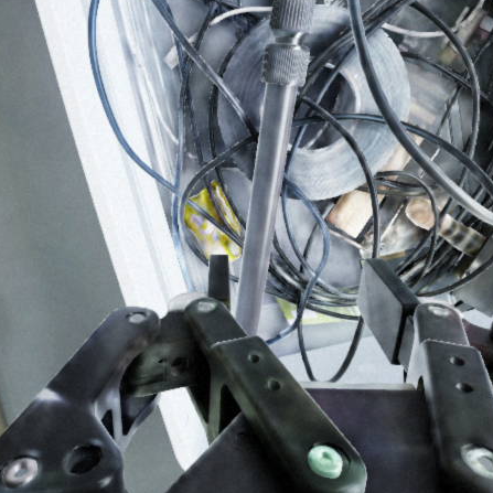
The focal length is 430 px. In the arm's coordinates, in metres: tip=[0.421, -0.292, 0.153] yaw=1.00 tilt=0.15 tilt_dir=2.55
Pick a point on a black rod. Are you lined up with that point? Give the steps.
Black rod: at (281, 55)
Where the gripper would land: (252, 204)
Gap right in the picture ≈ 0.013 m
Gap up in the picture ≈ 0.111 m
Picture right, in the arm's axes = (cos(yaw), sin(yaw)) = (cos(1.00), sin(1.00)) = (0.540, 0.841)
Picture up, in the arm's axes = (-sin(yaw), cos(yaw)) = (-0.841, 0.540)
Move = gap right × picture right + gap up × picture up = 0.013 × (0.540, 0.841) + 0.111 × (-0.841, 0.540) = (-0.086, 0.071) m
New position = tip + move = (0.421, -0.292) + (-0.086, 0.071) = (0.335, -0.221) m
Distance to move = √((-0.086)² + 0.071²) = 0.112 m
Lined up (within 0.02 m)? 0.112 ≥ 0.02, so no
